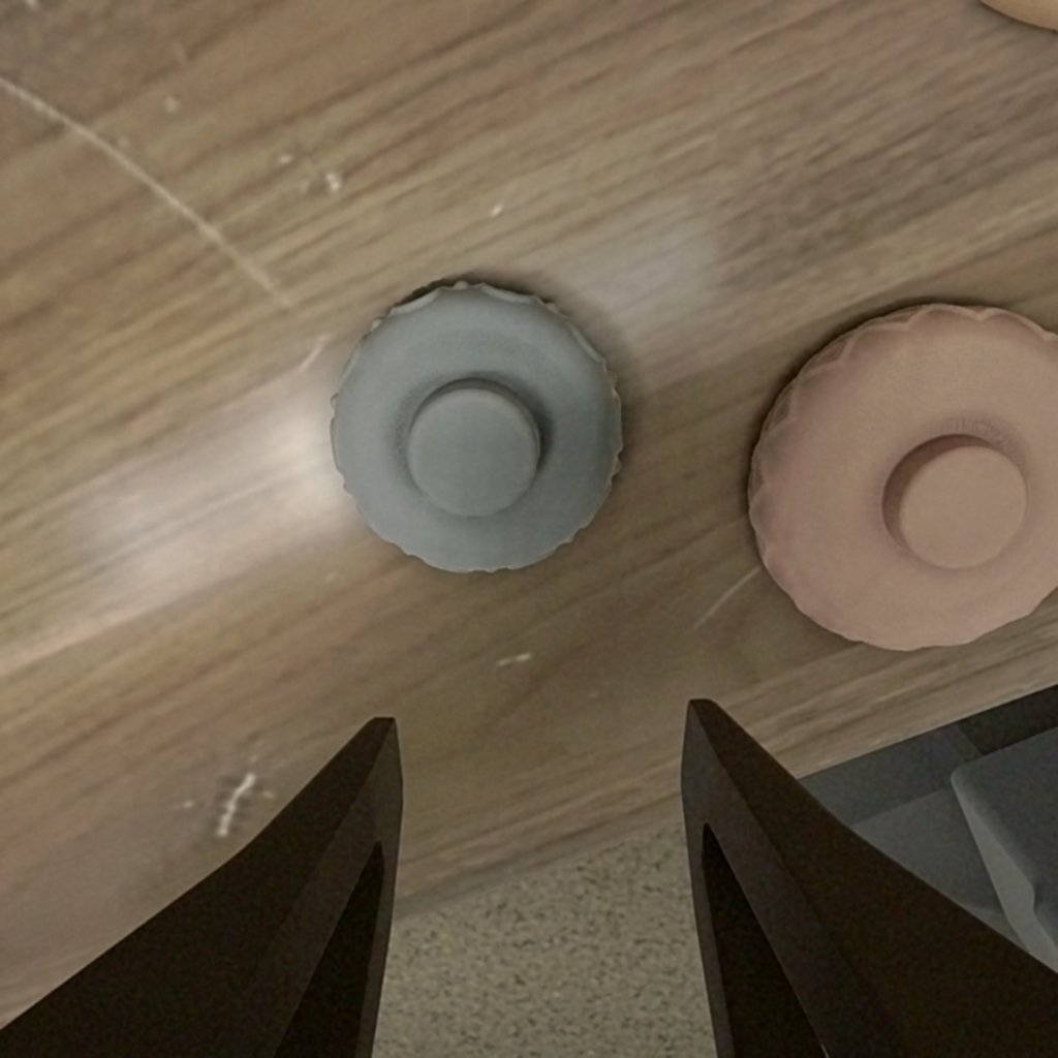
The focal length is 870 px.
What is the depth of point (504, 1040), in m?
1.397
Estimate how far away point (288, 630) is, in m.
0.210
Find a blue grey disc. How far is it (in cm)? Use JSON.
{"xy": [461, 383], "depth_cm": 16.9}
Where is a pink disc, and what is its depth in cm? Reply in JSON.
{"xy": [921, 500], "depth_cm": 17.2}
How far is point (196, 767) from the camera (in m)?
0.223
